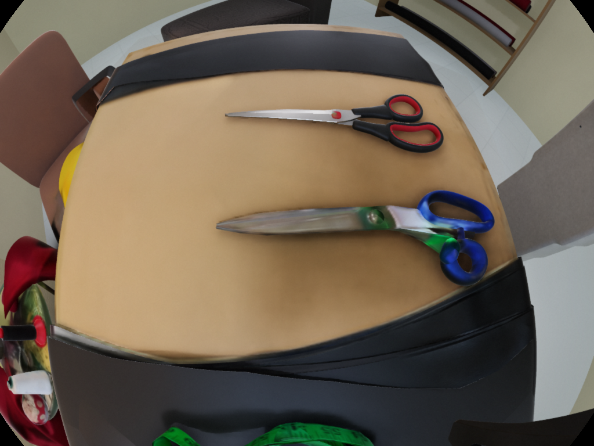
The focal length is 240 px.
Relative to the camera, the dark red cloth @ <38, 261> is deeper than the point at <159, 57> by 11.1 cm.
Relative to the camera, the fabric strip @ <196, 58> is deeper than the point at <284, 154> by 4.7 cm.
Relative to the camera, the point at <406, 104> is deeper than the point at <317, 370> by 10.2 cm.
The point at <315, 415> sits 13.1 cm from the camera.
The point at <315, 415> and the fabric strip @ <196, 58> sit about 40.6 cm from each other.
